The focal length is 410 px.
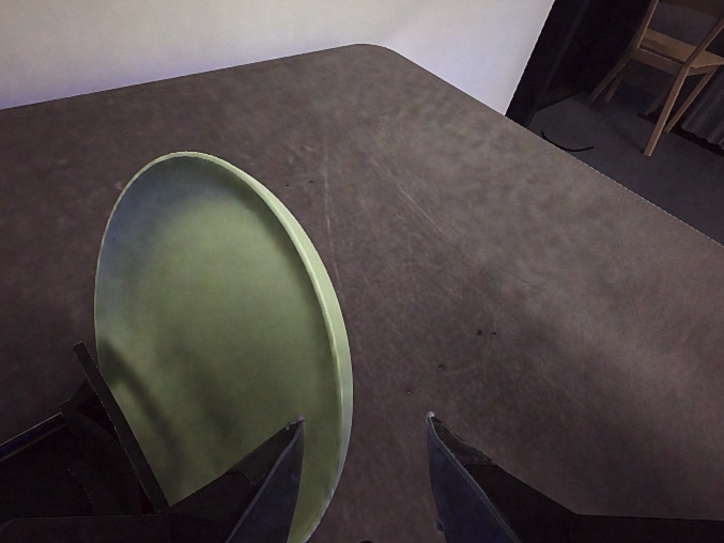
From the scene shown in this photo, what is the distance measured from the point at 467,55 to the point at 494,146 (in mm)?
539

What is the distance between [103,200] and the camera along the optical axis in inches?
15.11

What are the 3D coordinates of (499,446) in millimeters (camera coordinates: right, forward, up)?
(96, 287, -122)

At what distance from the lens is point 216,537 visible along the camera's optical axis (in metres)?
0.07

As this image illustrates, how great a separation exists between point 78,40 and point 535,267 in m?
0.56

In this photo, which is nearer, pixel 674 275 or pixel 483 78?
pixel 674 275

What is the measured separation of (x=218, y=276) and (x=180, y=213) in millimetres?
45

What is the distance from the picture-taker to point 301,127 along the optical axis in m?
0.51

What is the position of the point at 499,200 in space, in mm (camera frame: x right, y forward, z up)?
(161, 474, 83)

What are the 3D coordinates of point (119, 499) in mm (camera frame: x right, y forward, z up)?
(-130, 221, -122)

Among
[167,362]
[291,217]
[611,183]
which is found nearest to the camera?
[291,217]

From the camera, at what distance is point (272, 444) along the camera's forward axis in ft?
0.36

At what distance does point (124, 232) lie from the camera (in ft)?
0.77

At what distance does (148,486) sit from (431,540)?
0.16m

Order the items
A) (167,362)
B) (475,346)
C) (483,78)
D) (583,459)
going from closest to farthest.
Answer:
(167,362) < (583,459) < (475,346) < (483,78)

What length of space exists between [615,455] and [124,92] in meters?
0.64

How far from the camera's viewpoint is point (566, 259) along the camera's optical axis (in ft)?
1.39

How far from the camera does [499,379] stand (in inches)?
12.62

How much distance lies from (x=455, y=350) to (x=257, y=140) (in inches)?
13.13

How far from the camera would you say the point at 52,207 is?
369 millimetres

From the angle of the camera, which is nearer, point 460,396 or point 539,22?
point 460,396

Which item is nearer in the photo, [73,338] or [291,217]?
[291,217]

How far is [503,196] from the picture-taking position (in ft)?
1.58
